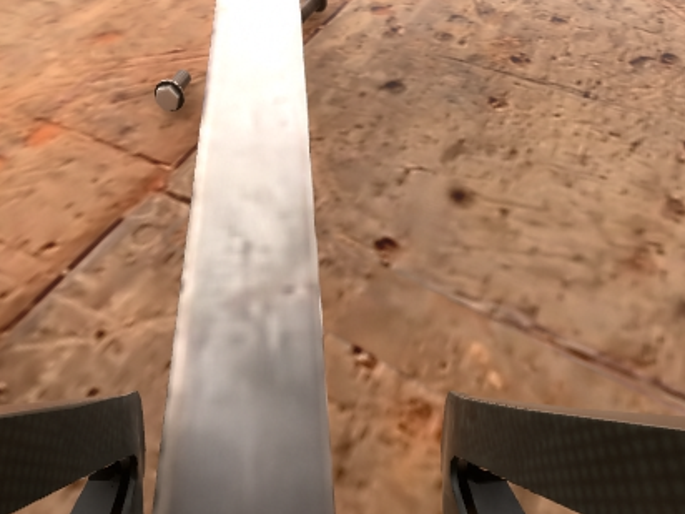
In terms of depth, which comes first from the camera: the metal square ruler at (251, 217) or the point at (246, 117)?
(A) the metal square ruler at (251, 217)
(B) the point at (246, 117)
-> A
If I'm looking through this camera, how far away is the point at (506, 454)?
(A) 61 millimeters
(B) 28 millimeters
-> A
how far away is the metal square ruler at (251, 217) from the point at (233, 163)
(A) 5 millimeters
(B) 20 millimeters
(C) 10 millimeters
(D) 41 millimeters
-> B
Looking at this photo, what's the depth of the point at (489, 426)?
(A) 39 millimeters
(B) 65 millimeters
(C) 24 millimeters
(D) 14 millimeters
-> B
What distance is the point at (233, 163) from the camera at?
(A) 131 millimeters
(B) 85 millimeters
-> A
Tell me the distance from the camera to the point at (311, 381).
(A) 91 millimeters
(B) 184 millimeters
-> A
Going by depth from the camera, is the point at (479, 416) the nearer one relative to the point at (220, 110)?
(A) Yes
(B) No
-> A
